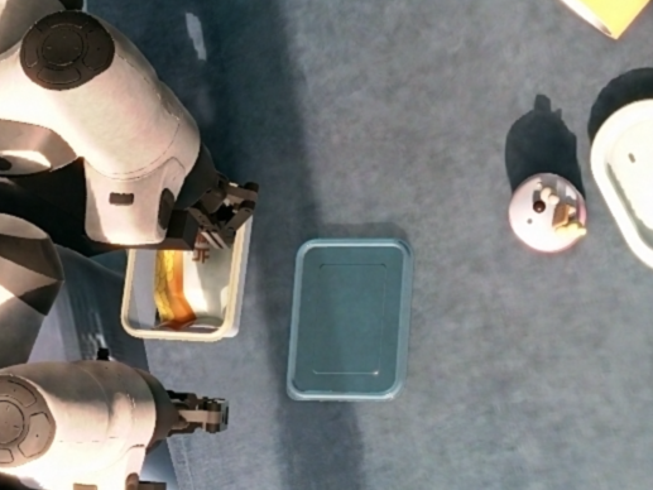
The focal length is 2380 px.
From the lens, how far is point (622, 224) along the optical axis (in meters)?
2.060

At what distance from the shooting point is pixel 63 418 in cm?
176.2

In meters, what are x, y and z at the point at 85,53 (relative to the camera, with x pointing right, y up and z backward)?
(-0.182, 0.144, -1.806)

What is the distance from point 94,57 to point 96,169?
14.1 cm

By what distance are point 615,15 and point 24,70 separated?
1.782 feet

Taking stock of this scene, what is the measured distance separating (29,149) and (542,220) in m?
0.470

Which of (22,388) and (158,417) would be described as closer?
(22,388)

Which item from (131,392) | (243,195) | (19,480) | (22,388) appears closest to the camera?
(22,388)

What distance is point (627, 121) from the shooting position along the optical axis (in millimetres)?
2088

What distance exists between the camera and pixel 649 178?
2074mm

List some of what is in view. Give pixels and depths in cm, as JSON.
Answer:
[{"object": "clear plastic food box", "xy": [143, 306], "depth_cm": 218.1}, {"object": "teal lid", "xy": [351, 361], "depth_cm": 212.7}]

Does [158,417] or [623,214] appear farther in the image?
[623,214]

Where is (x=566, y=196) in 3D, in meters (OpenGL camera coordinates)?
(0.209, 0.042, -2.063)

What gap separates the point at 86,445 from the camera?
5.894 feet

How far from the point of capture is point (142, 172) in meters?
1.905

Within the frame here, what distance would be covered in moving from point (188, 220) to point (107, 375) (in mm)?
151

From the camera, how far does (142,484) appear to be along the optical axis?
6.259 ft

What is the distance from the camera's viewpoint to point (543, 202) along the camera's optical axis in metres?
2.063
